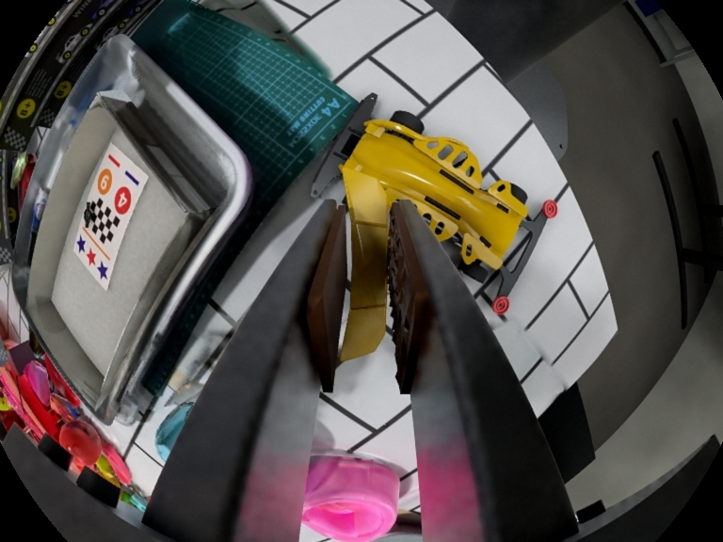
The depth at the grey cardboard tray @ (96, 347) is 175 mm.
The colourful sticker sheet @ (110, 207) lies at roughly 151 mm from the camera.
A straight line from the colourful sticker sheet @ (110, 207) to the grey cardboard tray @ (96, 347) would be 144 mm long.
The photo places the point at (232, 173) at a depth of 134 mm.
